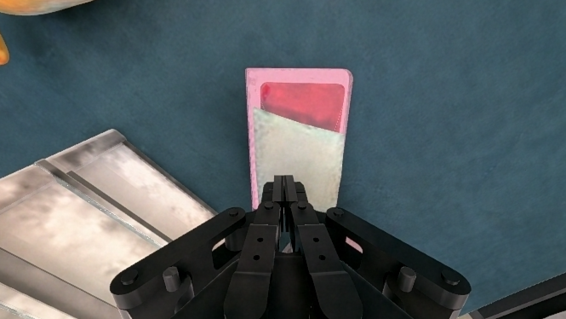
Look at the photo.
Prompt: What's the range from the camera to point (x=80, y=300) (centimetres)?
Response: 9.9

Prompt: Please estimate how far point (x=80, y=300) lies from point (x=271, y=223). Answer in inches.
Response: 3.9

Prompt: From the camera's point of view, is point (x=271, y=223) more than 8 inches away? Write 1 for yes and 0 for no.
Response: 0

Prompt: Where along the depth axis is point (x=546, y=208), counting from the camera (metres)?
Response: 0.246

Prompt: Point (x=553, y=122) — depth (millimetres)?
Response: 207

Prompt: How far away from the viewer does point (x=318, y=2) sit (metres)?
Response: 0.161

